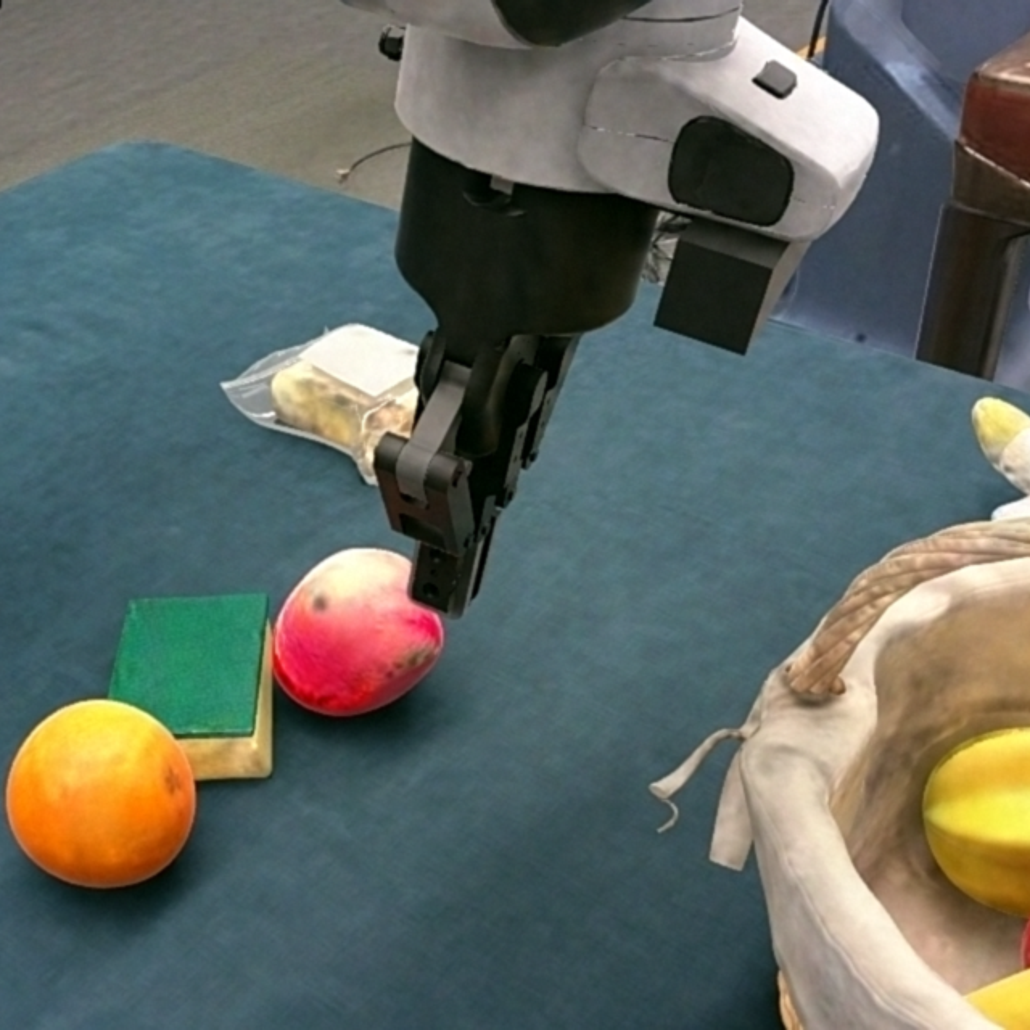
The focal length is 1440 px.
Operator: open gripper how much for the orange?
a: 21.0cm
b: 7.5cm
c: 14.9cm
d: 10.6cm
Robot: b: 7.5cm
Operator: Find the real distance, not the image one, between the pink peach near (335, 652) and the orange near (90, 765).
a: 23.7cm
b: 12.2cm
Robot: b: 12.2cm
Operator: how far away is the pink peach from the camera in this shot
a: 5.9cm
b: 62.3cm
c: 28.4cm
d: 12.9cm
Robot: b: 62.3cm
